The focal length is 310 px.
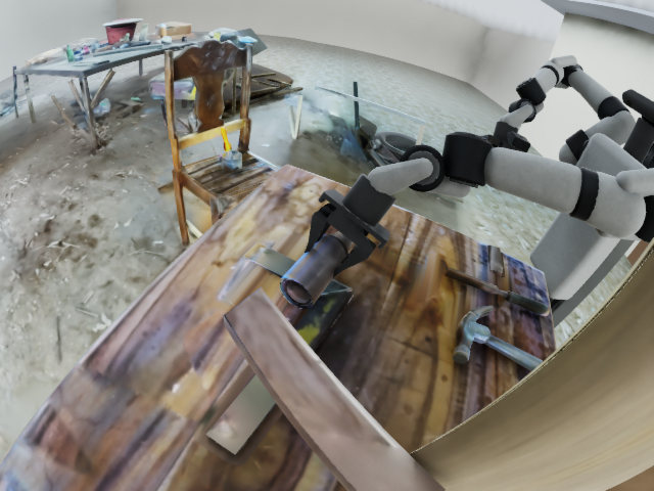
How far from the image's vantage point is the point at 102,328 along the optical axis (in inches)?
40.80

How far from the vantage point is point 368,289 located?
1.618 feet

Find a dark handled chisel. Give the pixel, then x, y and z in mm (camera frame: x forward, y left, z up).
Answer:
[545,308], at (500, -434, -125)

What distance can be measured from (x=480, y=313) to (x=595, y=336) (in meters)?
0.408

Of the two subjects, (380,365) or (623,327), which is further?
(380,365)

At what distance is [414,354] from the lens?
16.46 inches

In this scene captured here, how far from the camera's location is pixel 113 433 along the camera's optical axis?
0.828 ft

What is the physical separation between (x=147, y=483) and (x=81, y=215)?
1.794 metres

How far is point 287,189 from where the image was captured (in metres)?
0.656

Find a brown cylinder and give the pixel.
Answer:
[304,277]

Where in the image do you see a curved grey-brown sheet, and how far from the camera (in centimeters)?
(493, 256), 61.5 centimeters

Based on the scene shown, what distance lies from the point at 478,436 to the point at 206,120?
130.1 centimetres

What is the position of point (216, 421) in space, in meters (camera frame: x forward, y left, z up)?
(0.301, 0.128, -0.203)

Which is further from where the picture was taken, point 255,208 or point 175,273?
point 255,208

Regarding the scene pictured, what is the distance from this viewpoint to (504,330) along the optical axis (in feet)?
1.560

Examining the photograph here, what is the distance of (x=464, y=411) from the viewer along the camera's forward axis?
358mm

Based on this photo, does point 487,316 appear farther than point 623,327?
Yes

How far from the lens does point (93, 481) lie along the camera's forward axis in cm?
20.1

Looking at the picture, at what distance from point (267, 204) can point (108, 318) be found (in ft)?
3.374

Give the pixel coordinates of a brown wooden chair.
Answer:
(203, 172)

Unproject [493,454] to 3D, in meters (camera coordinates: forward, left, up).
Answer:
(0.156, -0.114, -0.143)
